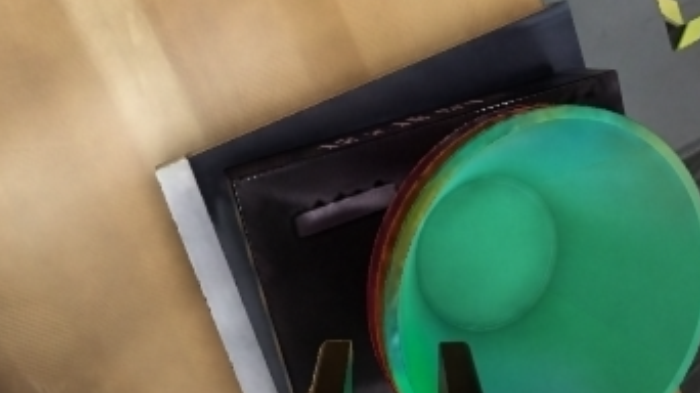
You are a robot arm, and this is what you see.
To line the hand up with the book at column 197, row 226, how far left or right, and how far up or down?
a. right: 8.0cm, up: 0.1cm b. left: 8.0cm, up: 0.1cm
b.
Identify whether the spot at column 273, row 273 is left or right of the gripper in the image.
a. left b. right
a.
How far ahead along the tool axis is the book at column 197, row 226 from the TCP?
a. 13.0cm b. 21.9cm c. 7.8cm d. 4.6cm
a.
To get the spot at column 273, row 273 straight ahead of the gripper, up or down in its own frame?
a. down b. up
a.
